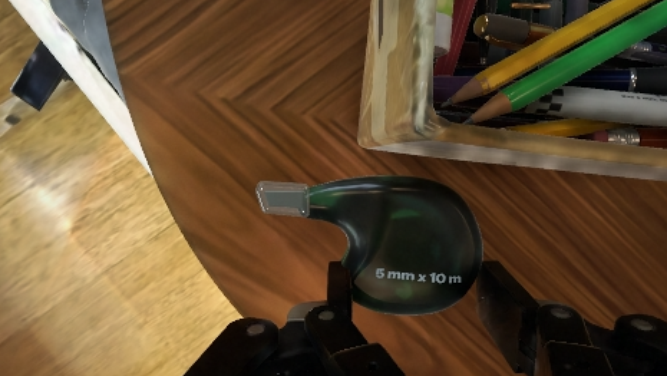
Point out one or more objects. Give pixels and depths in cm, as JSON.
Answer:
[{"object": "brown cardboard box", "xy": [406, 0], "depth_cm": 12.3}, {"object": "correction tape", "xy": [431, 231], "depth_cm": 15.4}]

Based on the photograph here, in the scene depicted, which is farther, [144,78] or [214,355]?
[144,78]

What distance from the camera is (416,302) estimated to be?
0.156 m

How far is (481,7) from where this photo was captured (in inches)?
7.01

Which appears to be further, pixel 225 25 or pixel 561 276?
pixel 561 276

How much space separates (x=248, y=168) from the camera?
213 millimetres

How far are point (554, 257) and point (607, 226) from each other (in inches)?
1.30

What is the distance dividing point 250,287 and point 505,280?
0.121m

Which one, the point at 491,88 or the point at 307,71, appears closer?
the point at 491,88

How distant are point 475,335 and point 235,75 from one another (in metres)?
0.176

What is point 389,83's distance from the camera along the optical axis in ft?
0.469

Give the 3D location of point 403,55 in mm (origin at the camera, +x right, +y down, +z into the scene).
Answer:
(19, -37, 123)

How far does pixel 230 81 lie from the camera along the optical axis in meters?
0.210

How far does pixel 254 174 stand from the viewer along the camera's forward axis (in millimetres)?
214

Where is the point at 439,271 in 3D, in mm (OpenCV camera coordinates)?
(37, 29, 155)

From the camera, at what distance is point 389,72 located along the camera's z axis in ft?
0.471

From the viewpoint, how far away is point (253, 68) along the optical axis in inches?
8.28
